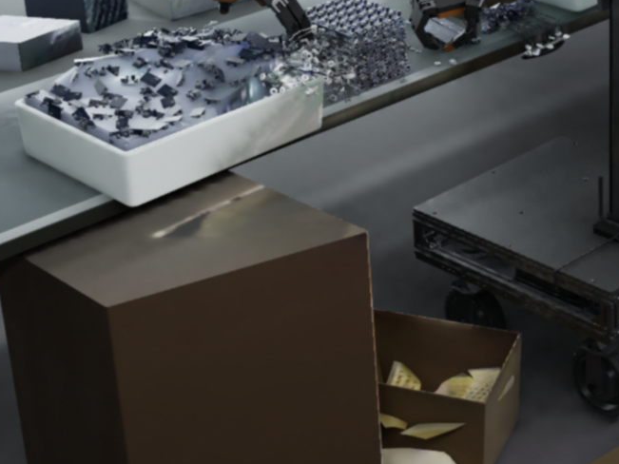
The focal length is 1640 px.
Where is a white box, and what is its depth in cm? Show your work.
Location: (208, 142)
Edges: (31, 156), (310, 132)
Size in the image = √((310 − 31)² + (156 − 132)²) = 280 px
Real size ≈ 59.0 cm
Depth = focal length × real size / size in the image = 1640 × 59.0 / 280 = 345.6 cm
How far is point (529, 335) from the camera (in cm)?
407.4
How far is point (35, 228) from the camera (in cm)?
315.6
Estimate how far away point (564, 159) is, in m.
4.066
